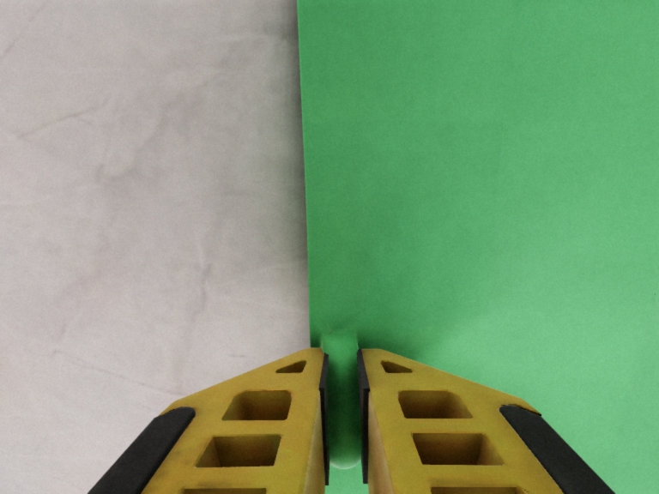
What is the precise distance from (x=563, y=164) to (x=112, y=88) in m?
0.116

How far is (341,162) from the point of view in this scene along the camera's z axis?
0.088 meters

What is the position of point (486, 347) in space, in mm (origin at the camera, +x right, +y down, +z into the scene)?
(42, 27, 108)

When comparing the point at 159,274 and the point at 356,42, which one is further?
the point at 159,274

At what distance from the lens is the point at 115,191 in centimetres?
11.3

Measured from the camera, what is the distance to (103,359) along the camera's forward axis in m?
0.131

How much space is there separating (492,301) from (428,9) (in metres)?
0.071

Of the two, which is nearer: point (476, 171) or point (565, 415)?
point (476, 171)

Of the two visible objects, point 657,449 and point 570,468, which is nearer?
point 570,468

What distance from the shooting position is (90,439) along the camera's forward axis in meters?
0.141

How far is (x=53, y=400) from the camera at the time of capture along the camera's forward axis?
137mm

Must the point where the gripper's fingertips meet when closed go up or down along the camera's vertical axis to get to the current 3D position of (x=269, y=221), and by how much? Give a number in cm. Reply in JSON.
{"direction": "up", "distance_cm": 3.6}

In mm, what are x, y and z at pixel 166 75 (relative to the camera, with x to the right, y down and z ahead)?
(-42, -44, 103)

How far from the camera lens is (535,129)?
0.095 m

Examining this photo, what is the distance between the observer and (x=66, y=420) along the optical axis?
13.9 centimetres

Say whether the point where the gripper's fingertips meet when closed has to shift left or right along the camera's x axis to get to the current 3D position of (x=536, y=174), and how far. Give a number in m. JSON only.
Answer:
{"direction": "right", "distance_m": 0.047}

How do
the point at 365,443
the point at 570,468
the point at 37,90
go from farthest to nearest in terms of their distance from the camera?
the point at 37,90
the point at 365,443
the point at 570,468

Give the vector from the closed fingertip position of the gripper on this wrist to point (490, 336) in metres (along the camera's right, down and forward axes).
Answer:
(0.040, -0.005, 0.010)

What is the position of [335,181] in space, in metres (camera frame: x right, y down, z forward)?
(0.001, -0.015, 0.089)

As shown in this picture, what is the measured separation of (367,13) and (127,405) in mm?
138

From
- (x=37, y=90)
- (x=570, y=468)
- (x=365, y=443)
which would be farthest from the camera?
(x=37, y=90)

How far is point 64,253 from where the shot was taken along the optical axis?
0.393 ft

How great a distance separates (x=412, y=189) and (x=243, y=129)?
48 millimetres

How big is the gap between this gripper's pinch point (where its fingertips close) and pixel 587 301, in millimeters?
69

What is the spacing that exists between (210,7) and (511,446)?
4.34 inches

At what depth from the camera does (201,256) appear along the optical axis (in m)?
0.118

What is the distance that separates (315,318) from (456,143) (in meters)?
0.052
